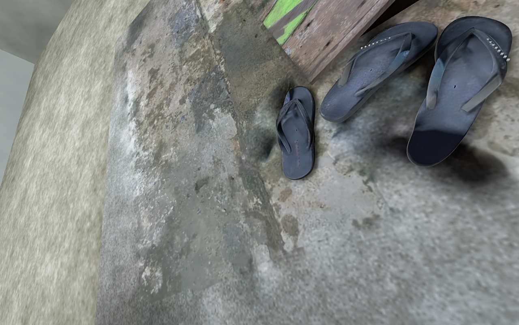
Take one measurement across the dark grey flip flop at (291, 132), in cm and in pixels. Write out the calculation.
Physical span ≈ 10.1 cm
Edges: (276, 132), (314, 132)
Apparent span = 314 - 276 = 38 px
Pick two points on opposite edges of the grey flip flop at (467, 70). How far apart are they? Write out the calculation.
Physical span ≈ 29.7 cm
Edges: (442, 160), (483, 17)
Apparent span = √((483 - 442)² + (160 - 17)²) = 149 px
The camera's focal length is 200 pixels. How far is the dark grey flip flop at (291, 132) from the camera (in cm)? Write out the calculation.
Depth = focal length · physical span / apparent span = 200 · 10.1 / 38 = 53.2 cm
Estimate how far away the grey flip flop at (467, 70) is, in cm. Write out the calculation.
Depth = focal length · physical span / apparent span = 200 · 29.7 / 149 = 39.9 cm
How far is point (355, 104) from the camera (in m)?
0.485
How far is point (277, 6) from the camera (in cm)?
68.0
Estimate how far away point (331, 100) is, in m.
0.521
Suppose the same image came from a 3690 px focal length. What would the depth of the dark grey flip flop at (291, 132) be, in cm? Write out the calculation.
Depth = focal length · physical span / apparent span = 3690 · 10.1 / 38 = 980.8 cm
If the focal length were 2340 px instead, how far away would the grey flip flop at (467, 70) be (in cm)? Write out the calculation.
Depth = focal length · physical span / apparent span = 2340 · 29.7 / 149 = 466.4 cm
